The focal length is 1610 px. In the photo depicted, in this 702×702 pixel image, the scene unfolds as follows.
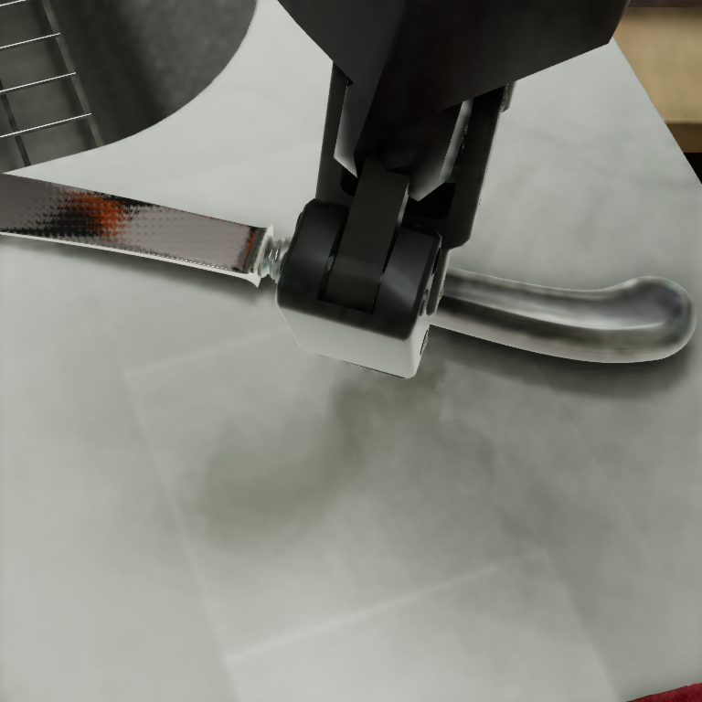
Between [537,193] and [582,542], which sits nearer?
[582,542]

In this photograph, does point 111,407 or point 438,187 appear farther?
point 111,407

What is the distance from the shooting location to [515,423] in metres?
0.411

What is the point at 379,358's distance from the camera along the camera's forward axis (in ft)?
1.090

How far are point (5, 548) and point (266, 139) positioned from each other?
140 mm

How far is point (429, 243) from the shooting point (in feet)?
0.997

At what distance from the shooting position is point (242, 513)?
0.393 metres

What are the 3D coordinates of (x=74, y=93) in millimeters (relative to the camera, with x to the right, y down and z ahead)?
(-131, -122, 760)

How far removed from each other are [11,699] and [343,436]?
10.3 centimetres

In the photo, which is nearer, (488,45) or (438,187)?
(488,45)

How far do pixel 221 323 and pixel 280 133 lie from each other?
6.5 cm

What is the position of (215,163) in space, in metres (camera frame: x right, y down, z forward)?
(-0.038, -0.052, 0.447)

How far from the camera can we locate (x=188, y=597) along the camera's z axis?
381 millimetres

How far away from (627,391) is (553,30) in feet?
0.516

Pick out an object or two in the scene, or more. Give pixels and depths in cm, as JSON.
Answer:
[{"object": "sink rack", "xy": [14, 133], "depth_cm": 71.1}, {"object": "silver knife", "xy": [599, 324], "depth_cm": 40.9}]

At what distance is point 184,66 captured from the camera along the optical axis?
0.643m

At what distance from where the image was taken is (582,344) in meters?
0.409

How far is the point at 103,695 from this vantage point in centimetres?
36.8
